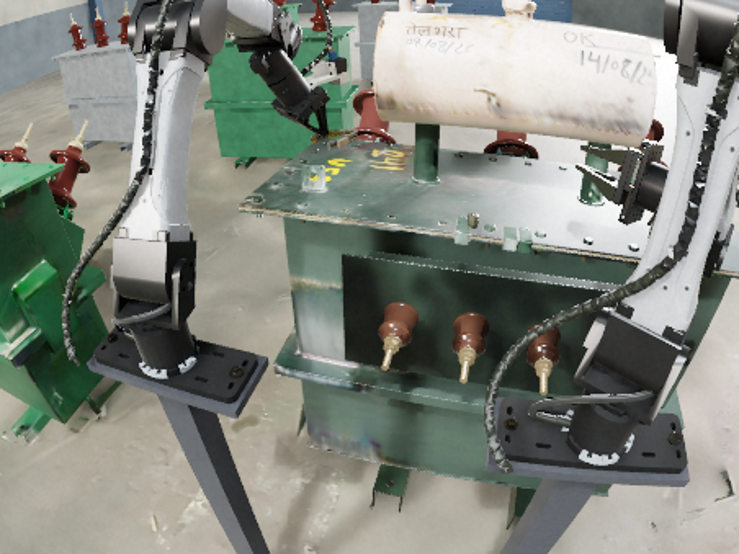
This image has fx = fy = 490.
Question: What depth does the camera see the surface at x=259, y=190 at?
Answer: 82.3 cm

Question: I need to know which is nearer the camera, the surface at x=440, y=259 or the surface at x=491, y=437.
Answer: The surface at x=491, y=437

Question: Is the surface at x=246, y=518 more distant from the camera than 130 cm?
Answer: No

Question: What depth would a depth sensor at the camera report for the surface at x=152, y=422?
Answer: 136.5 cm

